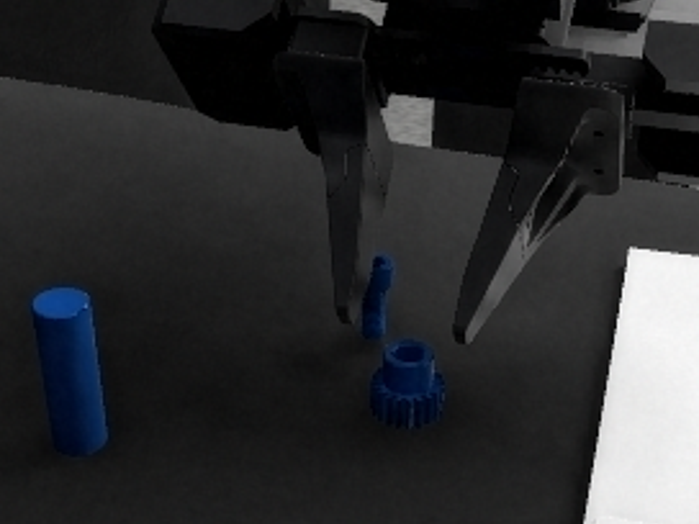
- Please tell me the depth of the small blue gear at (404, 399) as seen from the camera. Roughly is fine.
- 39 centimeters, roughly.
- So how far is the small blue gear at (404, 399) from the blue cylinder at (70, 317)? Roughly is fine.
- Looks like 10 centimeters.
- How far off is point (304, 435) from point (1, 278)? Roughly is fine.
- Somewhere around 14 centimeters.
